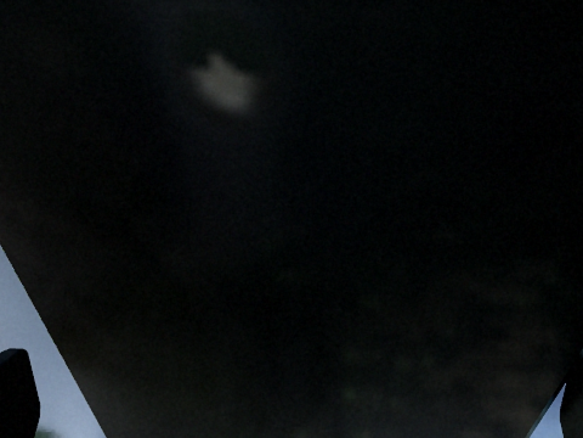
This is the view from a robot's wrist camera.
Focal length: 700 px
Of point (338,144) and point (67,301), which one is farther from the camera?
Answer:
point (67,301)
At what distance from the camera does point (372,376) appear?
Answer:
11.4 centimetres
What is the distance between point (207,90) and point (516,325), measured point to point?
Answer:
5.4 centimetres
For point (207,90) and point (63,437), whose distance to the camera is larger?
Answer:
point (63,437)
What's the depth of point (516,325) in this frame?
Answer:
9.5 centimetres
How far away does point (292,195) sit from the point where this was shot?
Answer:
8.2 centimetres
